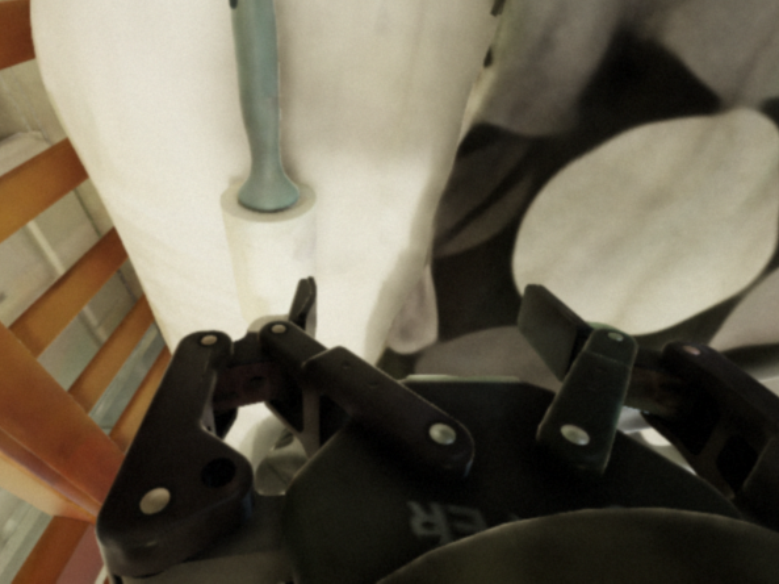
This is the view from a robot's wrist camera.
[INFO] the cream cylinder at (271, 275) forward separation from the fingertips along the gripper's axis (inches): 3
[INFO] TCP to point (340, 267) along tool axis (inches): 5
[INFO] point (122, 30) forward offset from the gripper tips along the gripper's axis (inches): 4
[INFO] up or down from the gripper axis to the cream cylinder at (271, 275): down
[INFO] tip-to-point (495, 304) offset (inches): 2 to the right, 1 down, 1 forward
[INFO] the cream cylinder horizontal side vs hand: left
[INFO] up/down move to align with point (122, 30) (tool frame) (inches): 5 up
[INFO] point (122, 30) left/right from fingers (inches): 6 to the left
